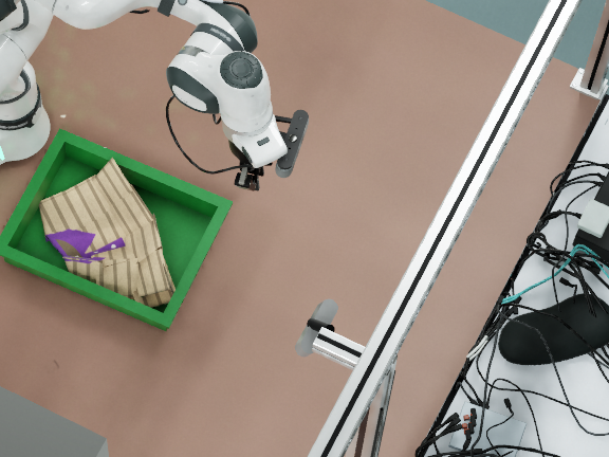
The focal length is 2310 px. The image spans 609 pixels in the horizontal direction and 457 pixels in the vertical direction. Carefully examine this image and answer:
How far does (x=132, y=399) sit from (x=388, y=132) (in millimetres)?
754

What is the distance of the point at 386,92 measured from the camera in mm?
4648

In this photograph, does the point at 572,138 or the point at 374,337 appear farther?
the point at 572,138

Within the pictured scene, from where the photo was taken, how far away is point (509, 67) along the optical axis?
468.2cm

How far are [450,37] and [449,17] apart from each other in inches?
1.84

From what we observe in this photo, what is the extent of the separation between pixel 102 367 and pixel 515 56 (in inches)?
41.86

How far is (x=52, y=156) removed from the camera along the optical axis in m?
4.487

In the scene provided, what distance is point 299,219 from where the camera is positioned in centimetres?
452.6

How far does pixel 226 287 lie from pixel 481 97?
65.9 centimetres

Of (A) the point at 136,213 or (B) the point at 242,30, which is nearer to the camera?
(B) the point at 242,30

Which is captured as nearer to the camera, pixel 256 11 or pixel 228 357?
pixel 228 357

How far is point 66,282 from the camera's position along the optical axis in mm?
4379

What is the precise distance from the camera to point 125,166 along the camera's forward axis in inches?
176.51

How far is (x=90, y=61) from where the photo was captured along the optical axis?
465.2cm

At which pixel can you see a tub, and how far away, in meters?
[186,242], 4.492 meters

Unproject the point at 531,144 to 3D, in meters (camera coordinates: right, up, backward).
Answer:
(0.453, 0.168, -4.612)

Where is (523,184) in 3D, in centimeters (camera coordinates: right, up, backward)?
(43.4, 8.7, -457.5)

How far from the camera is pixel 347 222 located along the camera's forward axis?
4.527 m
